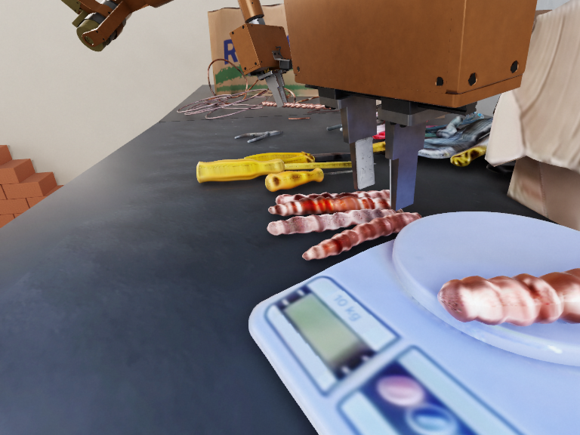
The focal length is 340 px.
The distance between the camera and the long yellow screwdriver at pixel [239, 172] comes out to 17.0 inches.
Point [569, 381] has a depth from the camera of 5.4 inches.
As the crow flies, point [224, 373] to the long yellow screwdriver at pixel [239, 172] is 11.4 inches.
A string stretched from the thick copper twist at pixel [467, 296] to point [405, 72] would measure 4.3 inches.
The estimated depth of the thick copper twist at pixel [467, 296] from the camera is 5.7 inches.
